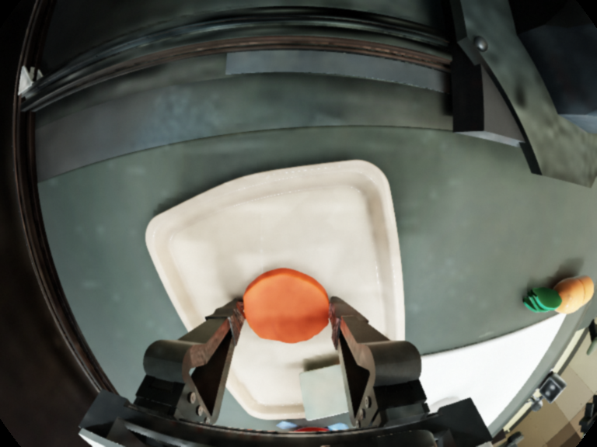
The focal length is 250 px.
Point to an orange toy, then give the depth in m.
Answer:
(564, 298), 0.136 m

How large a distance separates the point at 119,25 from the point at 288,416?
0.363 metres

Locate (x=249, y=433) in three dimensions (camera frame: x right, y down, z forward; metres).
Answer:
(-0.017, 0.072, 0.061)

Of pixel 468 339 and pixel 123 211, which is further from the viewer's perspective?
pixel 468 339

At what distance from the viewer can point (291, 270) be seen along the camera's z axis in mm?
145

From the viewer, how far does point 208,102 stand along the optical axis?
0.405 ft

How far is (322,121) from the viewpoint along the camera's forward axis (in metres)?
0.127

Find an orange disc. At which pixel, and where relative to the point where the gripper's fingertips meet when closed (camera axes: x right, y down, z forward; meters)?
(303,299), offset (0.011, -0.008, -0.010)

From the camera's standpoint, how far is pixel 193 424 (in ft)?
0.204

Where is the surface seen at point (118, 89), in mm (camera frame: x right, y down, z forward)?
(-122, -91, 118)

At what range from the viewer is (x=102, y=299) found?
16.4 centimetres

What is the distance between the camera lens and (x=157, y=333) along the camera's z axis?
0.564 feet

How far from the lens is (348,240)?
0.143 metres

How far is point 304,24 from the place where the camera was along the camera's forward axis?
0.099 meters

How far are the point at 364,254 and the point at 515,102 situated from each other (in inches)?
4.88

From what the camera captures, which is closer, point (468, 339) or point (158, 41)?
point (158, 41)

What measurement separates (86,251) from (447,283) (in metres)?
0.289

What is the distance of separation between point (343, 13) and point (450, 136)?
3.76 inches

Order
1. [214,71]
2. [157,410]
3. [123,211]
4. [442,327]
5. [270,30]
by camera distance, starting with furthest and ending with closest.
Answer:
1. [442,327]
2. [123,211]
3. [214,71]
4. [270,30]
5. [157,410]
